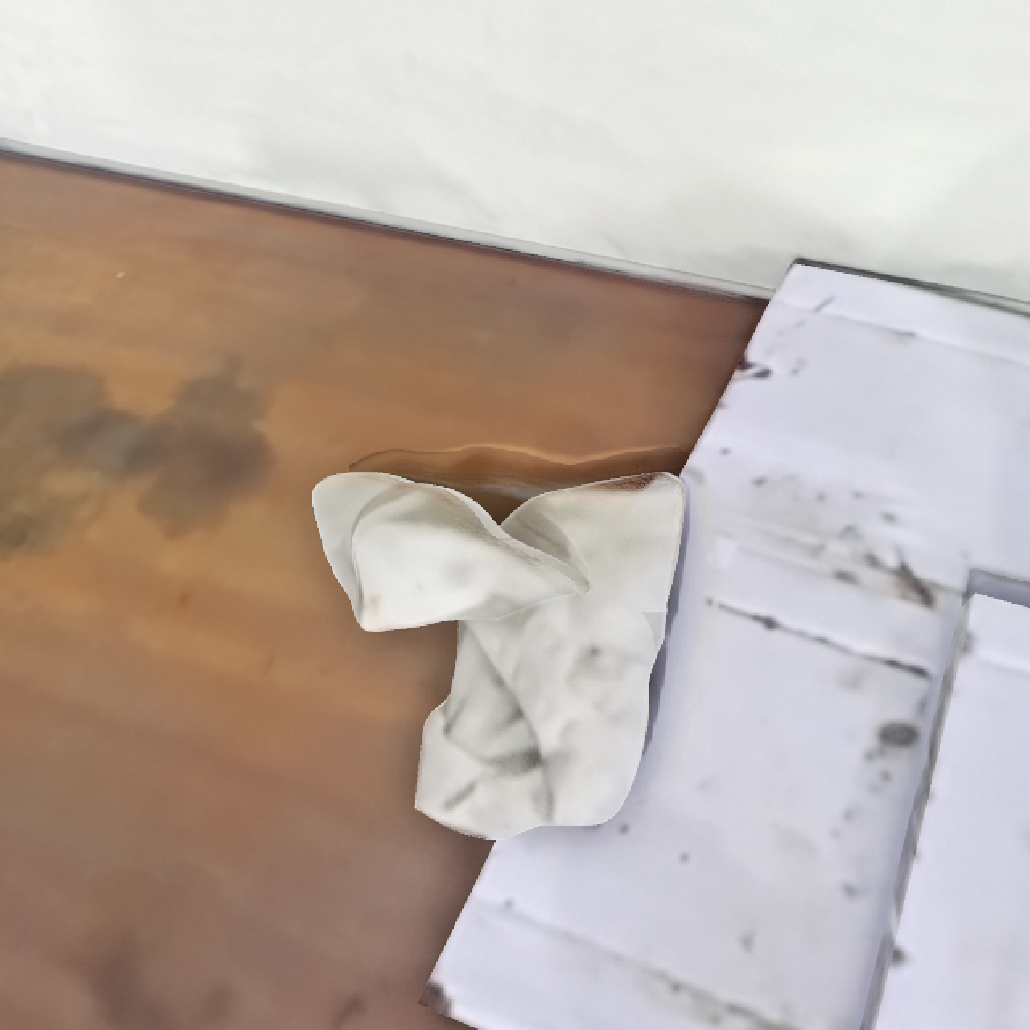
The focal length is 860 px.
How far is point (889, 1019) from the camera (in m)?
0.159
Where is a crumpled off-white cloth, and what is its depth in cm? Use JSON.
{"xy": [551, 654], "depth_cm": 18.8}
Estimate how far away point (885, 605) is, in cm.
21.1
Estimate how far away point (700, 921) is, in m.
0.177
